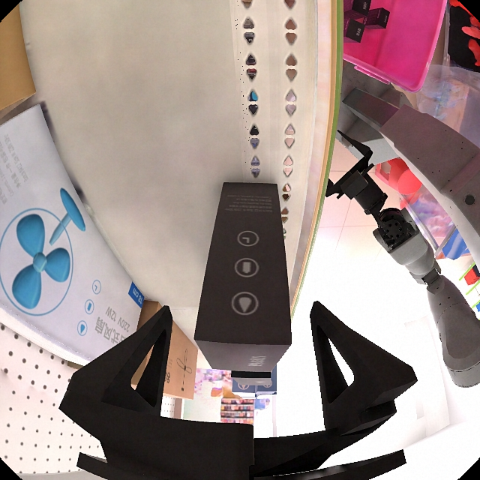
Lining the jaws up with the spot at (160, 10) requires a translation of 48 mm left and 184 mm up.
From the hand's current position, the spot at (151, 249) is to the left.
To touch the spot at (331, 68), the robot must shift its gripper 53 mm right, 142 mm up and 44 mm forward.
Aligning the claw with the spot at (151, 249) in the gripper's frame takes 98 mm left and 24 mm down.
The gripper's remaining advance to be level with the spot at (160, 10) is 46 mm.
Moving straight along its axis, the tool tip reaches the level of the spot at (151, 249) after 105 mm.
